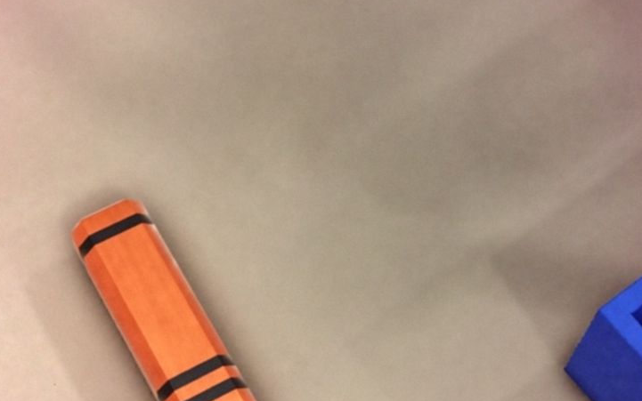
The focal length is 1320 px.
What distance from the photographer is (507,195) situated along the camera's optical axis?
13.04 inches

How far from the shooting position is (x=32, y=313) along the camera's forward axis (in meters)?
0.310

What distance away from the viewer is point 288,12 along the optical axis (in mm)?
354

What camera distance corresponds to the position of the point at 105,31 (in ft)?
1.143

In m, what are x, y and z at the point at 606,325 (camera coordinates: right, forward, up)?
(0.060, 0.278, -0.026)

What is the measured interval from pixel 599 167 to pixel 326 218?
71 mm

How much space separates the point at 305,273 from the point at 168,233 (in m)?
0.035

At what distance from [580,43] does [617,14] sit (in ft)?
0.049

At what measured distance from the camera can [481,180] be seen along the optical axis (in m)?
0.333

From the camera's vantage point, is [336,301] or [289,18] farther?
[289,18]

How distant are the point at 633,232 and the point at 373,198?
65 millimetres

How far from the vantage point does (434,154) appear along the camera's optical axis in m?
0.336

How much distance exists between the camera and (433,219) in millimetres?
327

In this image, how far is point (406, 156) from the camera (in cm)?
33.5

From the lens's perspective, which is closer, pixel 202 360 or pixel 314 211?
pixel 202 360

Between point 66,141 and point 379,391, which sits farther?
point 66,141

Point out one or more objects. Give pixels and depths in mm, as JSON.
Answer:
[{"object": "big screwdriver", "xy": [179, 383], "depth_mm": 288}]

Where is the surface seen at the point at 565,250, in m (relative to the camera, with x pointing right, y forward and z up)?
(0.060, 0.325, -0.012)
